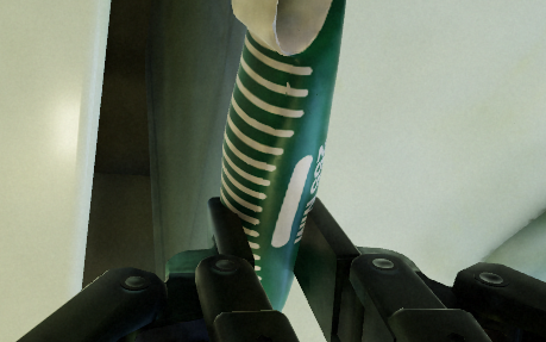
Quick one: depth of the point at (114, 85)?
1.294 metres
Please report the distance between the lens and the point at (353, 94).
0.333 metres
Depth ordering question: the scrub brush at pixel (278, 169) in front of the point at (425, 304) relative to the camera? (yes/no)
No
What is the distance between the camera and the point at (444, 30)?
0.320 metres
Find the real distance, not the image one, between the point at (357, 240) and the scrub brush at pixel (278, 169).
0.272 metres
What depth does the camera see the point at (478, 271) at?
0.128 metres
depth of the point at (212, 181)
0.456 metres
